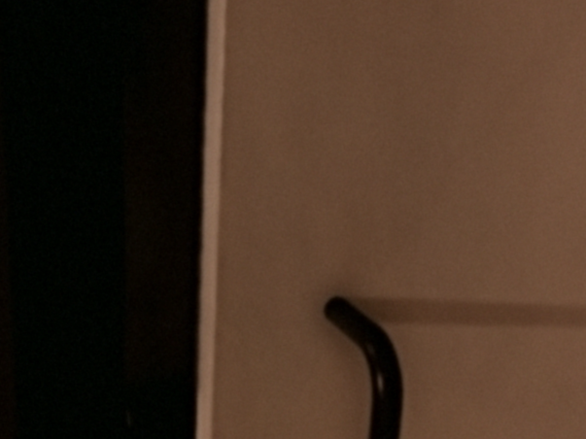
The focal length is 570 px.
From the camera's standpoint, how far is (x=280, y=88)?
0.131 metres

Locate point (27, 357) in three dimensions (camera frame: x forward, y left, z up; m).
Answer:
(0.674, 0.286, -0.154)

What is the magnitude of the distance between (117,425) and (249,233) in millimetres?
635

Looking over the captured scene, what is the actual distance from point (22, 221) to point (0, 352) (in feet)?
0.474

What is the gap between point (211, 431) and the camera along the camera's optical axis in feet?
0.461

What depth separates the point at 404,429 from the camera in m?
0.159

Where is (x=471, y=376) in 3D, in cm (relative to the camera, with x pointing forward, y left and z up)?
(16.4, -5.4, -4.7)

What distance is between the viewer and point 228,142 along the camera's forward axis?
5.12 inches

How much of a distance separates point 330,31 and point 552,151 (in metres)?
0.074

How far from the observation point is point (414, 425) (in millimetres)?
160

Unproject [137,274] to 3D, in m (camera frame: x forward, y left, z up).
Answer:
(0.658, 0.165, -0.062)

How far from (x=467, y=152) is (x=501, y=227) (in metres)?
0.025

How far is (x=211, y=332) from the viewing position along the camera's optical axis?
138mm

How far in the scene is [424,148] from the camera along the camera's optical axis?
0.476 ft

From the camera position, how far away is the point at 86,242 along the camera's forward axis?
672 millimetres

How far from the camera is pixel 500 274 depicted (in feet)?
0.526

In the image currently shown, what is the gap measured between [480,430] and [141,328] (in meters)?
0.552
